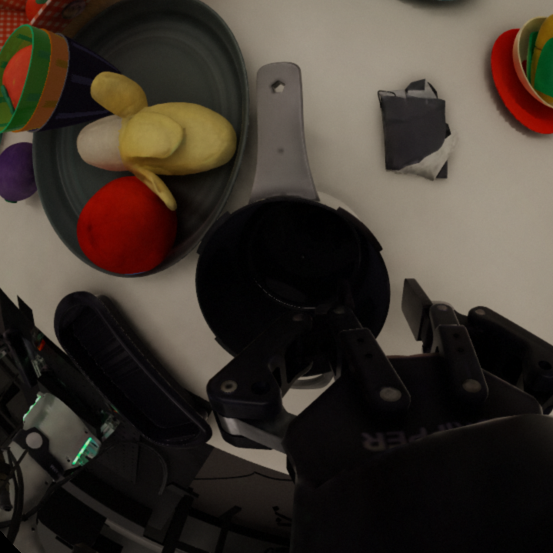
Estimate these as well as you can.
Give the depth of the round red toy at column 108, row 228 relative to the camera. approximately 6.6 inches
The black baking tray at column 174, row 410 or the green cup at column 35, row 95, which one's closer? the green cup
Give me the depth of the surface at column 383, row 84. approximately 6.6 inches
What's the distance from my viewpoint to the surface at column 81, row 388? approximately 18.2 inches
